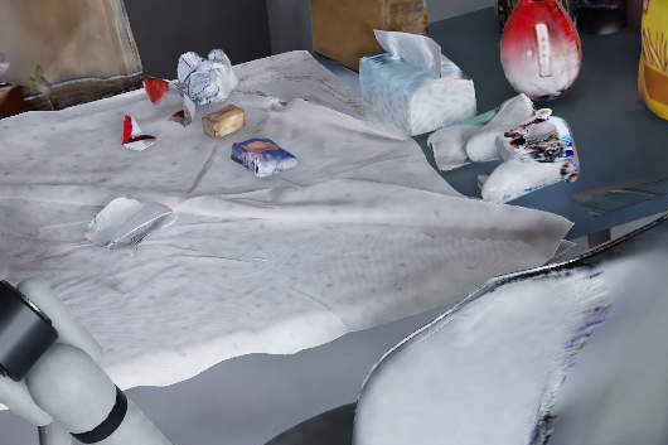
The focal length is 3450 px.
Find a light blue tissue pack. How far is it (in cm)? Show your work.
Pixel: (443, 92)
Edges: (380, 117), (443, 54)
Size in pixels = √((443 − 380)² + (117 − 54)²) = 89 px
Actual size ≈ 11.1 cm
Depth = focal length × actual size / size in pixels = 3450 × 11.1 / 89 = 430.3 cm
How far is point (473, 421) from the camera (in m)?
3.599
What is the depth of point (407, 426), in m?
3.597
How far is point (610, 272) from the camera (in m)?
3.515
